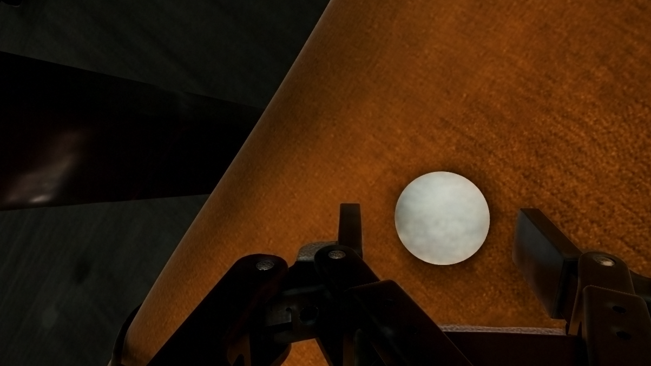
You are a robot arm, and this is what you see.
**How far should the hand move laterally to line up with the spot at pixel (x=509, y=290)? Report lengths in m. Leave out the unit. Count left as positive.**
-0.034

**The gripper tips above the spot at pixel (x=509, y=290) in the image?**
yes

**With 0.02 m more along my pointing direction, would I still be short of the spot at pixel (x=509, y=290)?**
no

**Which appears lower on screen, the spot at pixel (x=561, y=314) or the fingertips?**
the spot at pixel (x=561, y=314)

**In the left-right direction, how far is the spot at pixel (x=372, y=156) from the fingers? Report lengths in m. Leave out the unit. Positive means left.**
0.022

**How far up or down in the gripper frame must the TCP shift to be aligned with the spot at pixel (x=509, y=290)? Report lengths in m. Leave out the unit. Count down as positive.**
0.033

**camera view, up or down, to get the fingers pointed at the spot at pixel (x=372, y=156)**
up

